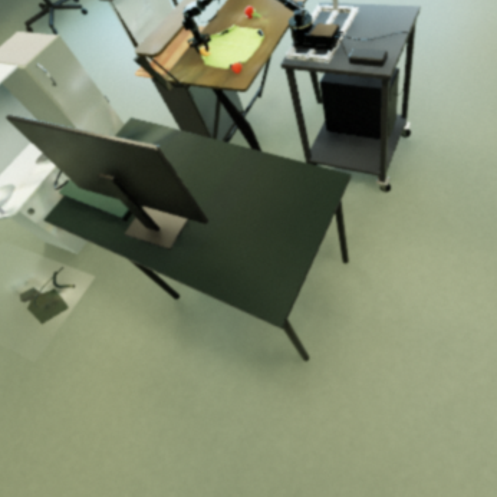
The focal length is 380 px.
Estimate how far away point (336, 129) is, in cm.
212.4
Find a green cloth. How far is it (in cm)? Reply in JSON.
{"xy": [229, 39], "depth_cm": 178.7}
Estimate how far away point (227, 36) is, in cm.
180.2
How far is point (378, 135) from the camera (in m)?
2.038
